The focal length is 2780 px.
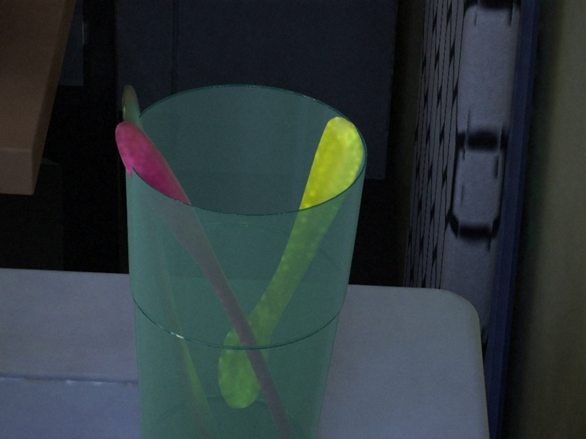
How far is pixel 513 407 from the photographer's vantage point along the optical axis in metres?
1.520

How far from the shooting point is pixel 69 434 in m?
1.073

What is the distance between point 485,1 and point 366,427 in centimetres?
31.1

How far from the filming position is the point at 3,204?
2.866 m

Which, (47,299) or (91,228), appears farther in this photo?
(91,228)

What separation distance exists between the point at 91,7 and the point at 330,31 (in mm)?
1363

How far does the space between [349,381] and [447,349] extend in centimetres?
4.8

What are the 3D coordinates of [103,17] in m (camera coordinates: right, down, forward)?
(-0.100, -0.107, 1.466)

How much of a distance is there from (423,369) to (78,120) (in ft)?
1.411

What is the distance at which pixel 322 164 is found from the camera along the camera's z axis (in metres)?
0.982

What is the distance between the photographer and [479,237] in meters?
1.397

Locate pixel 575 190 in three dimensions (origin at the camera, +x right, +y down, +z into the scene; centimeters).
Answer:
(12.9, -1.3, 126.8)

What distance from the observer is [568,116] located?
1310mm

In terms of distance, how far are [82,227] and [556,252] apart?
0.318 m

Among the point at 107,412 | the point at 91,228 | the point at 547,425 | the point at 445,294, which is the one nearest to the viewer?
the point at 107,412

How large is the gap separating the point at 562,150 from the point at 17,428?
36.8 cm

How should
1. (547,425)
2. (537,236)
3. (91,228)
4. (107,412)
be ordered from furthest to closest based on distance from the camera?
(91,228) > (537,236) > (547,425) > (107,412)

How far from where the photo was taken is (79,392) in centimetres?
109.6

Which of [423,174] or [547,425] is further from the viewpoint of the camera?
[423,174]

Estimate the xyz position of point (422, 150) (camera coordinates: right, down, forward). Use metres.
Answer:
(0.077, -0.041, 1.651)

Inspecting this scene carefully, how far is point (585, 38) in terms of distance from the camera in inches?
49.50

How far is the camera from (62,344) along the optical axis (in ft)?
3.694
